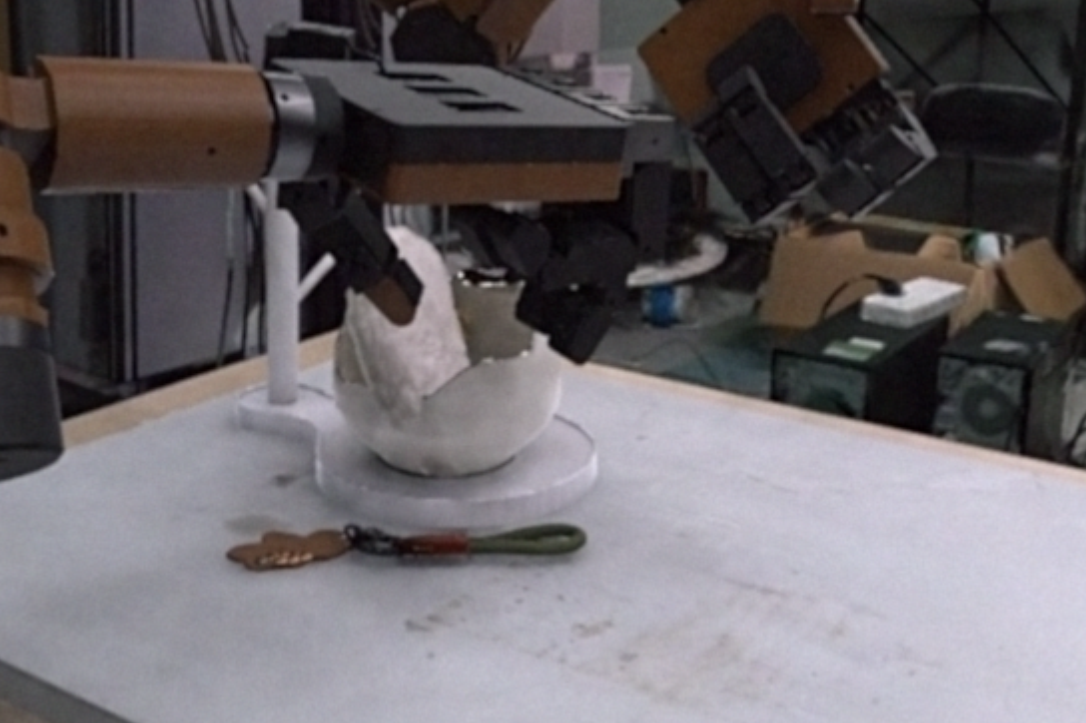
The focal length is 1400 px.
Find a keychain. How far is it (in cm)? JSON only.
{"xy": [322, 548], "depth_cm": 73.1}
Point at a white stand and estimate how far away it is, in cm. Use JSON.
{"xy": [348, 472], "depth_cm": 81.0}
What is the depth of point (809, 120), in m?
0.902
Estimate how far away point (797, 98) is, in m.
0.901
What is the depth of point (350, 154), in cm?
57.5
